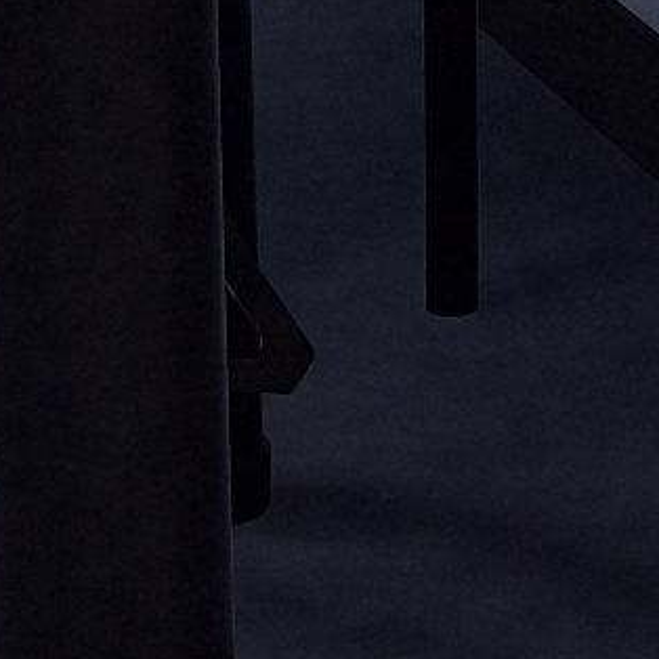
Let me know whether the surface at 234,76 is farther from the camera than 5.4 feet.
Yes.
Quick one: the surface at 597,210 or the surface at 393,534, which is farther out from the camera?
Farther: the surface at 597,210
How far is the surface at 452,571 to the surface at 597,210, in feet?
The distance is about 1.4 feet.
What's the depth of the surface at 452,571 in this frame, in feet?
Depth: 6.9 feet.
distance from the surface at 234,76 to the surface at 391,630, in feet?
0.8 feet or so.
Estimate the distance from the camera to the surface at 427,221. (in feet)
I'd say 7.7 feet.
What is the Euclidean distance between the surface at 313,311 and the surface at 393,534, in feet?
0.8 feet
